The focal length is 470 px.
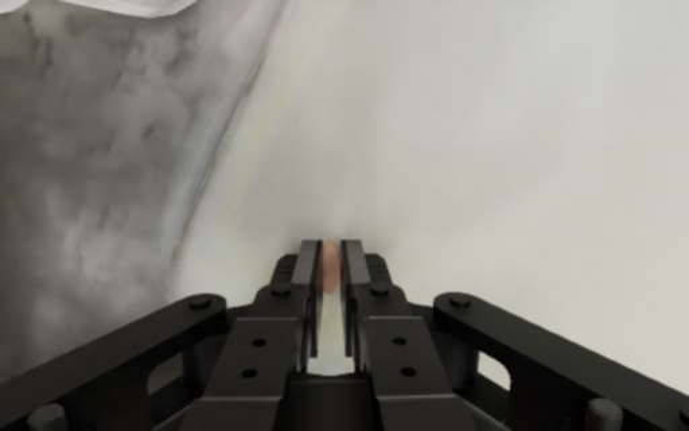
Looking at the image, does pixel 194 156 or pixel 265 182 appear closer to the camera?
pixel 265 182

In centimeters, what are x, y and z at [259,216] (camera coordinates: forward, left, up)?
(15.5, 2.8, 0.0)

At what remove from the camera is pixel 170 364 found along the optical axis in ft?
0.66

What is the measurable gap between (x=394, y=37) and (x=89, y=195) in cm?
12.8

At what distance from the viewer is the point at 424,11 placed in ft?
0.45

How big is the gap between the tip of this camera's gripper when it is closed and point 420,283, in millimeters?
32

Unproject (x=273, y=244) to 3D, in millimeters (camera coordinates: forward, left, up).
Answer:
(158, 24, -10)

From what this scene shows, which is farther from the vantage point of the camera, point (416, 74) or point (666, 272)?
point (666, 272)

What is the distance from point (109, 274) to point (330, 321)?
0.307 ft

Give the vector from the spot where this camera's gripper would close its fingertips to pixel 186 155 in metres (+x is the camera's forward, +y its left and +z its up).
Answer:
(0.023, 0.055, 0.042)

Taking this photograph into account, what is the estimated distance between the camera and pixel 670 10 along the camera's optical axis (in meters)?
0.14

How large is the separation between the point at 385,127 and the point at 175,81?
0.260 feet

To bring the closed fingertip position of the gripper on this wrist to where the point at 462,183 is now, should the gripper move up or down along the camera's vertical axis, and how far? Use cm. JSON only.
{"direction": "up", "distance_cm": 3.0}

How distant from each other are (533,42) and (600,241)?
71 millimetres

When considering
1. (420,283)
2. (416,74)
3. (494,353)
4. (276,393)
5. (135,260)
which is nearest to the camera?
(276,393)

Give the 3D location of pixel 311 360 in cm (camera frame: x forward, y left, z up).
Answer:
(17.1, 1.2, -5.3)

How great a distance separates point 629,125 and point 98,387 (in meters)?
0.16

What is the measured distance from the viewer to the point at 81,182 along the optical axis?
0.18m

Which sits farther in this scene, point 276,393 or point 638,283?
point 638,283

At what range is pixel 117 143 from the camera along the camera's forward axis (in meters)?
0.17

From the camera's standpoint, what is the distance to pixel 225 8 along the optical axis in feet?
0.53

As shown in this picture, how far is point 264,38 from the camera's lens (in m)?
0.17

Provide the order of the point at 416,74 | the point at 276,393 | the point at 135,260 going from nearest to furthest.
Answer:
the point at 276,393, the point at 416,74, the point at 135,260

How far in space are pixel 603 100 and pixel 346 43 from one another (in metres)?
0.08

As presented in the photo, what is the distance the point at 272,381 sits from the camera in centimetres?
7.3

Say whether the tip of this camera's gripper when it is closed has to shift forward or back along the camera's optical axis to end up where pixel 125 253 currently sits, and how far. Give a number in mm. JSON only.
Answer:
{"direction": "forward", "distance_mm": 34}

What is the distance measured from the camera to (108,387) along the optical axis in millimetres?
85
